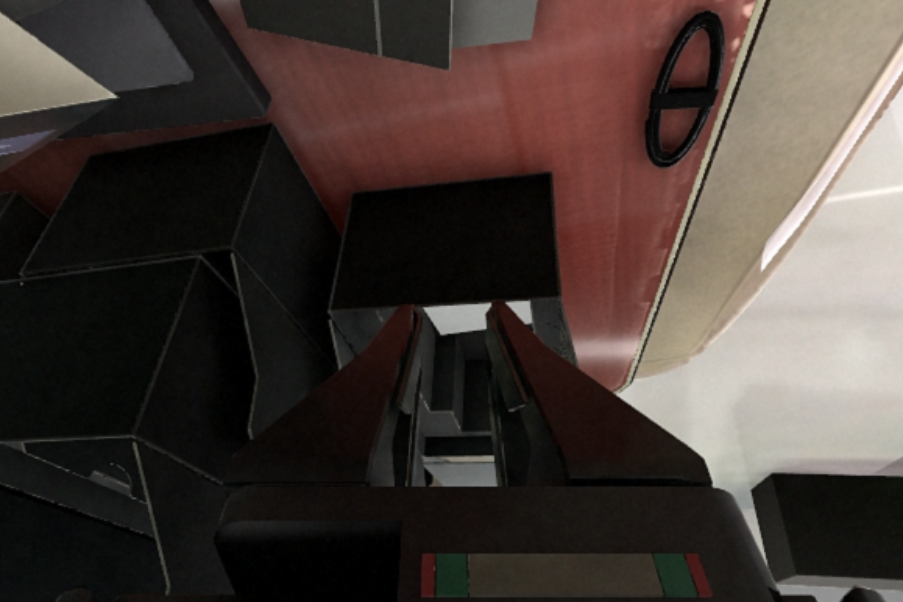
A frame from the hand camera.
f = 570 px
Are the gripper and the spot at (326, 293) aligned to within 1.9 inches? Reply YES or NO. NO
Quick sanity check: is the spot at (169, 60) closer than 4 inches to the end effector tips? Reply YES or NO. NO
Is the tool tip left of the spot at (75, 336)? Reply YES or NO. NO
What's the camera's distance to the spot at (75, 336) in inches? around 7.8 inches
Range to the spot at (326, 293) in inches? around 10.8 inches
